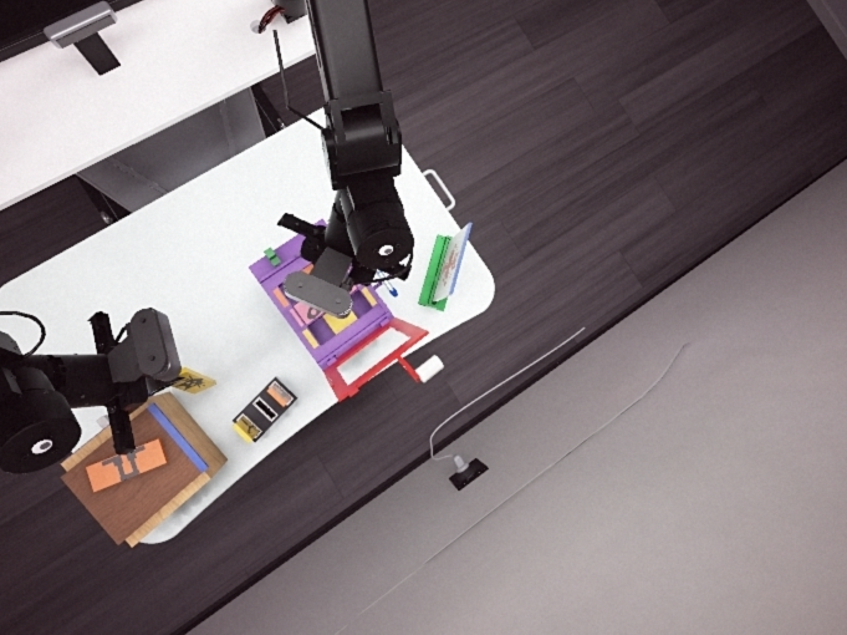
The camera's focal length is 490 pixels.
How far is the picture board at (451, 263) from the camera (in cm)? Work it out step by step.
Actual size ≈ 11.9 cm
Opposite edges: (442, 298), (461, 229)
Size in pixels = √((461 - 442)² + (298 - 229)²) = 72 px
Distance from the camera = focal length × actual size / size in pixels = 490 × 11.9 / 72 = 81.0 cm
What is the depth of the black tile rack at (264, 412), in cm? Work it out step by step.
Actual size ≈ 7.9 cm
Opposite edges: (251, 423), (287, 386)
Size in pixels = √((287 - 251)² + (423 - 386)²) = 52 px
Distance from the camera = focal length × actual size / size in pixels = 490 × 7.9 / 52 = 74.4 cm
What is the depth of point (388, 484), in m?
1.40
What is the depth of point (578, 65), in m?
1.77
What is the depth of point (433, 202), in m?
0.90
